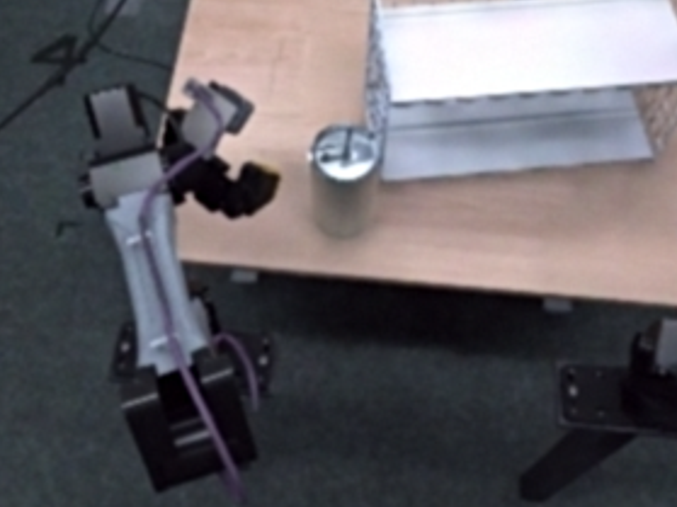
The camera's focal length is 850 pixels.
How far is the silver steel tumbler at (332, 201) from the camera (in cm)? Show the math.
Physical size ≈ 8.1 cm
Edges: (310, 200), (373, 204)
Size in pixels = √((373 − 310)² + (204 − 200)²) = 63 px
Distance = focal length × physical size ÷ size in pixels = 850 × 8.1 ÷ 63 = 109.3 cm
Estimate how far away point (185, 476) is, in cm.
71.2
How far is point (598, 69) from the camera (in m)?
1.054
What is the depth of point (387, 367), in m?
1.737
